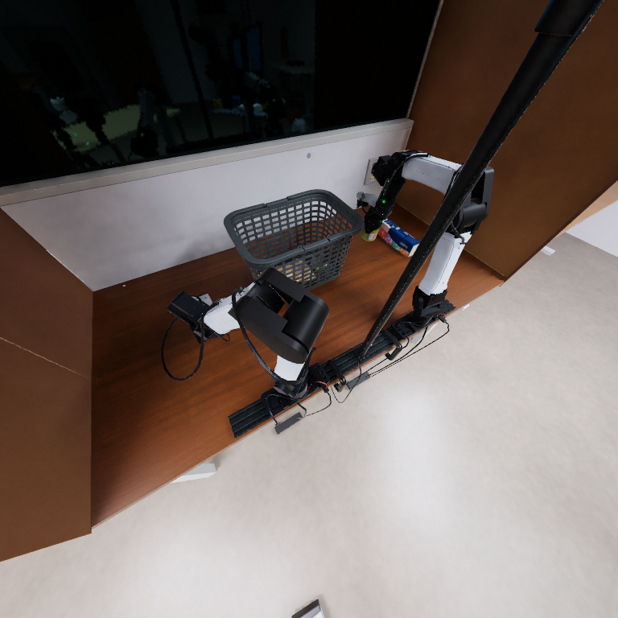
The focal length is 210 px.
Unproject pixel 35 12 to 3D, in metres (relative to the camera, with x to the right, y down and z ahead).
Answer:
(-0.599, -0.648, 0.467)

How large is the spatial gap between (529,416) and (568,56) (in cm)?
166.9

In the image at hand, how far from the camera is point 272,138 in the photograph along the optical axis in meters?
0.86

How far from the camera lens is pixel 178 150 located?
0.74m

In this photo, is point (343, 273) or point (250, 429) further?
point (343, 273)

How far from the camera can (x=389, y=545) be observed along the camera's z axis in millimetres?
985

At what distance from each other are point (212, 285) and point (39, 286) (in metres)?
0.48

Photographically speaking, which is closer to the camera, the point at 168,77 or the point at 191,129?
the point at 168,77

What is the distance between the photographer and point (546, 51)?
17.5 centimetres

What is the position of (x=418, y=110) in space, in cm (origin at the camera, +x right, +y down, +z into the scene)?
(52.6, -95.6, 102.9)

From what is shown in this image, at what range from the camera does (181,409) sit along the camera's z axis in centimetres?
63.3

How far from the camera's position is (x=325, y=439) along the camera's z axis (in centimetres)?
122.6

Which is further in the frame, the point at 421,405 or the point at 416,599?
the point at 421,405

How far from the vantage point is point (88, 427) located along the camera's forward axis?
590 millimetres

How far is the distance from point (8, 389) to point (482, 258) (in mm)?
1618

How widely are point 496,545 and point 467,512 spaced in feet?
0.46

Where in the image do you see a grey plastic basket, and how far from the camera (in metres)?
(252, 264), 0.613 metres

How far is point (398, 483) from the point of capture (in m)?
1.12
